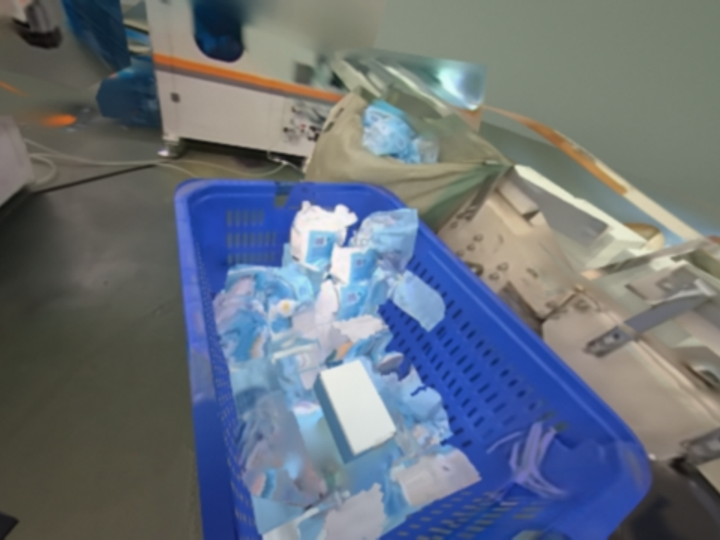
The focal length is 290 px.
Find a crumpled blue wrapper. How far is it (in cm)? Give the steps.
Pixel: (293, 479)
Opposite edges: (240, 476), (307, 453)
Size in the image = √((307 - 240)² + (476 - 453)²) = 71 px
Physical size ≈ 9.0 cm
Depth = focal length × physical size / size in the image = 290 × 9.0 / 71 = 36.8 cm
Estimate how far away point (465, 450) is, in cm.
55.5
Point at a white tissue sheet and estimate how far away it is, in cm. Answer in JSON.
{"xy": [351, 516], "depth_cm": 42.6}
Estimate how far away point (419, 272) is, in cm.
64.8
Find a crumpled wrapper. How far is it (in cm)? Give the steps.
Pixel: (429, 419)
Opposite edges: (411, 428), (443, 408)
Size in the image = √((443 - 411)² + (428 - 408)²) = 38 px
Physical size ≈ 7.8 cm
Depth = focal length × physical size / size in the image = 290 × 7.8 / 38 = 59.5 cm
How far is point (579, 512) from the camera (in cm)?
29.7
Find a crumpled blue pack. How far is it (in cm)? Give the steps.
Pixel: (282, 287)
Opposite edges: (284, 268), (295, 331)
Size in the image = √((295 - 284)² + (331 - 268)²) = 64 px
Physical size ≈ 13.7 cm
Depth = focal length × physical size / size in the image = 290 × 13.7 / 64 = 62.1 cm
